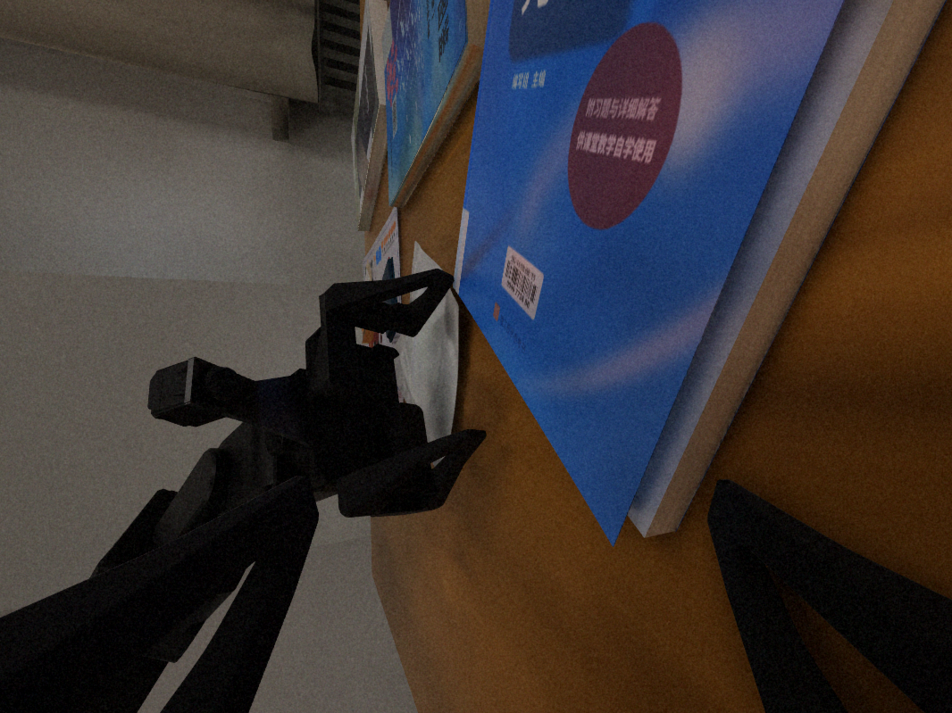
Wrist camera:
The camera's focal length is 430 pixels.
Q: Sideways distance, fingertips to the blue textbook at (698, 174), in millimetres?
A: The lateral offset of the blue textbook at (698, 174) from the gripper fingertips is 40 millimetres right.
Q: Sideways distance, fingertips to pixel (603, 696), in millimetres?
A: The lateral offset of pixel (603, 696) from the gripper fingertips is 31 millimetres right.
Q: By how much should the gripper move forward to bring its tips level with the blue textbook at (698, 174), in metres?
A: Depth-wise, along the approach, the blue textbook at (698, 174) lies in front of the fingers by 0.017 metres.
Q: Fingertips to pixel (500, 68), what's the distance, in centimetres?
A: Measured from the fingertips, pixel (500, 68) is 19.1 centimetres away.
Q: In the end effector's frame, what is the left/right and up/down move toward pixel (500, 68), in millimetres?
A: In the gripper frame, pointing the fingers straight at pixel (500, 68) calls for a shift of 8 millimetres left and 109 millimetres up.
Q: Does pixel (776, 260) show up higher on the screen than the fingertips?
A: Yes.
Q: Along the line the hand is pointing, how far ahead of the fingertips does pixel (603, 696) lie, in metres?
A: The axial distance from the jaws to pixel (603, 696) is 0.009 metres.
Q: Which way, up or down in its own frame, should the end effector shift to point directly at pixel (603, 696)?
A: For pointing at pixel (603, 696), the required vertical shift in the gripper's frame is down.
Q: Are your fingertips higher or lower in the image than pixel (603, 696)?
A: The fingertips are higher in the image.
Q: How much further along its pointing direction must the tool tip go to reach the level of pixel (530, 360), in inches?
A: The forward offset of pixel (530, 360) from the gripper's fingertips along the tool axis is 2.7 inches.
